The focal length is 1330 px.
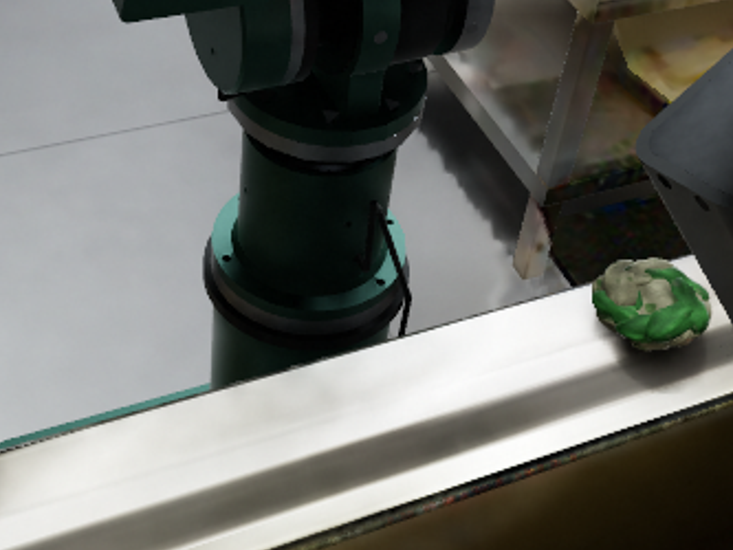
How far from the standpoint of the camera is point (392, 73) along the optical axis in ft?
2.708

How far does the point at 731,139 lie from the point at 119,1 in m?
0.356

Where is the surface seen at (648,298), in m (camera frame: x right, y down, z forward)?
(0.121, 0.010, 0.566)

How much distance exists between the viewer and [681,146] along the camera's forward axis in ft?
1.108

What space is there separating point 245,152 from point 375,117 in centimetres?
10.1

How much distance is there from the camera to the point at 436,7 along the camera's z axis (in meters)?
0.753

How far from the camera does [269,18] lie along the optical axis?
0.711 m

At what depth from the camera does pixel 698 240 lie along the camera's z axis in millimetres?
352

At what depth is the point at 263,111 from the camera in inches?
30.94

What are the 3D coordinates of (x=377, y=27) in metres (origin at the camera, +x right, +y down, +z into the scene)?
(0.006, -0.137, 0.736)

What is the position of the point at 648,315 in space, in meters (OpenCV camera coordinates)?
(0.120, 0.017, 0.560)

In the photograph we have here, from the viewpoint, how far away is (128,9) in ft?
1.994

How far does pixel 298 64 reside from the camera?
0.741 m

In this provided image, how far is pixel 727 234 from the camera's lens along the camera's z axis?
0.328m
